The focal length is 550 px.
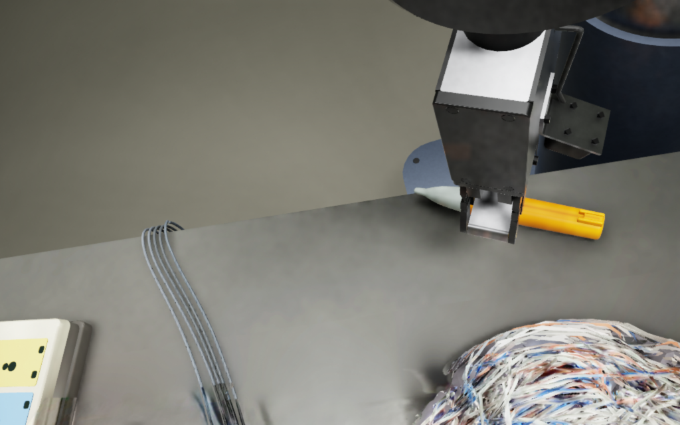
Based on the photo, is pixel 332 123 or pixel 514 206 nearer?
pixel 514 206

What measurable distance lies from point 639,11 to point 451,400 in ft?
0.978

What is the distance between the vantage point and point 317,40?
164.4 centimetres

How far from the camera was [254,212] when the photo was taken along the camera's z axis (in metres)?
1.422

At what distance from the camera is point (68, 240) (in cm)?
153.0

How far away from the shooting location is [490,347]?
1.303ft

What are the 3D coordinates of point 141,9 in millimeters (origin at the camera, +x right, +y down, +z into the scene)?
(-693, -707, 1919)

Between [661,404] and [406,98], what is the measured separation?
3.955 ft

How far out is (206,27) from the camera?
179.2 centimetres

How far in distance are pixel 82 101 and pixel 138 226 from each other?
1.847ft

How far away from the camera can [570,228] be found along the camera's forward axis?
42.6cm

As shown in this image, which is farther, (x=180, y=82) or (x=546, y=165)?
(x=180, y=82)

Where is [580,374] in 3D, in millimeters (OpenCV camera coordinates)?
(151, 102, 346)

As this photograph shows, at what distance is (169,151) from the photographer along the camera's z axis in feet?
5.213

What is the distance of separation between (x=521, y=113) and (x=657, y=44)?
24.0 centimetres

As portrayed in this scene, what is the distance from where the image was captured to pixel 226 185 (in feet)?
4.866

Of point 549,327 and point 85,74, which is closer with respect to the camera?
point 549,327
